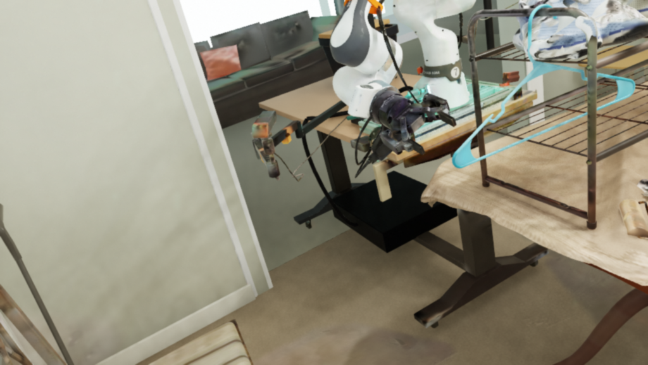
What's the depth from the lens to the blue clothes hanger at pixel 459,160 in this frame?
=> roughly 91.0 cm
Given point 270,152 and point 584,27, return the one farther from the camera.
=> point 270,152
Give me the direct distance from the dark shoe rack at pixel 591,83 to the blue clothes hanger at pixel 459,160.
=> roughly 24.8 cm
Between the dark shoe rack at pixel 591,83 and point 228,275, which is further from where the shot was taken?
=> point 228,275
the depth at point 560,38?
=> roughly 83.1 cm
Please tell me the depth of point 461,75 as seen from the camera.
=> roughly 160.3 cm
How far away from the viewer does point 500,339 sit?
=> roughly 174.3 cm
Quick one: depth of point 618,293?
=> roughly 180.9 cm
